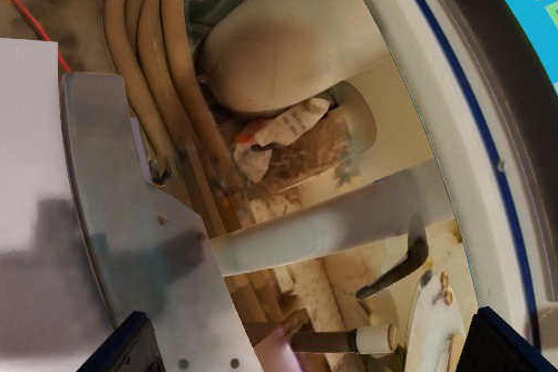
The steel infeed fence at column 186, row 287 closer than 37 centimetres to the fingertips? Yes or no?
Answer:
Yes.
What's the distance between the gripper's fingertips and the spot at pixel column 415, row 23? Answer in centimetres. Number only.
Answer:
22.8
From the wrist camera view, is the spot at pixel column 211, row 365 on the gripper's left side? Yes or no?
Answer:
Yes.
What is the forward (approach-axis) distance from the jaw tips to the spot at pixel column 211, row 365? Answer in centimetres. Number only.
Answer:
12.8
